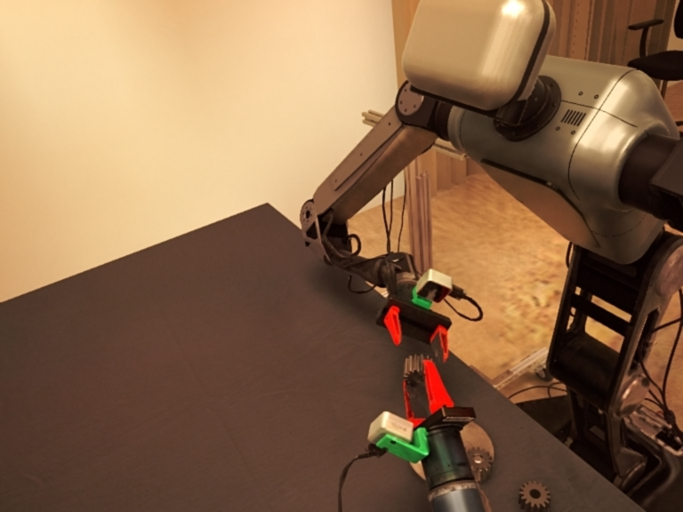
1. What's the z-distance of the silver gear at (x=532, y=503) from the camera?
0.753 metres
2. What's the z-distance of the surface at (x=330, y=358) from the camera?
1.086 metres
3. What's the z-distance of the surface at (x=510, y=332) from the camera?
2.362 metres
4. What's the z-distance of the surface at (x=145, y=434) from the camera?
0.983 metres
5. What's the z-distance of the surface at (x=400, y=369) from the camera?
1.036 metres
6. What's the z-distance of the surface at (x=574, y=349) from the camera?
1.175 metres
